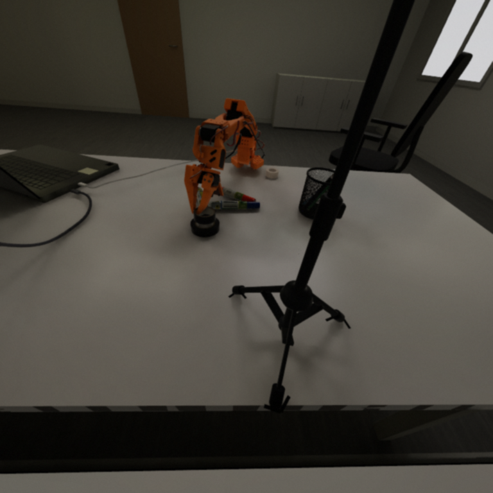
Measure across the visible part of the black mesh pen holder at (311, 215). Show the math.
Physical size ≈ 13.0 cm
Opposite edges: (305, 216), (322, 167)
Size in pixels = √((322 - 305)² + (216 - 167)²) = 52 px
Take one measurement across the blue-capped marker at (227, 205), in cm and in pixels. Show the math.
Physical size ≈ 9.7 cm
Opposite edges: (208, 205), (247, 205)
Size in pixels = 247 - 208 = 39 px
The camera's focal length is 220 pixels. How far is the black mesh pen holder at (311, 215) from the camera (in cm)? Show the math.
Distance = focal length × physical size / size in pixels = 220 × 13.0 / 52 = 55.0 cm
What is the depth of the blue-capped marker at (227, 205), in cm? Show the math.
Distance = focal length × physical size / size in pixels = 220 × 9.7 / 39 = 54.7 cm
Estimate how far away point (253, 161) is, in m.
0.73
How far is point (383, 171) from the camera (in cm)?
155.4
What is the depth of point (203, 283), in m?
0.39
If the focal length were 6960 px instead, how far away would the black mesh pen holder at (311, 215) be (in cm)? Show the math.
Distance = focal length × physical size / size in pixels = 6960 × 13.0 / 52 = 1740.0 cm
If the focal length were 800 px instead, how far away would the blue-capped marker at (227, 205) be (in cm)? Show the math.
Distance = focal length × physical size / size in pixels = 800 × 9.7 / 39 = 199.0 cm
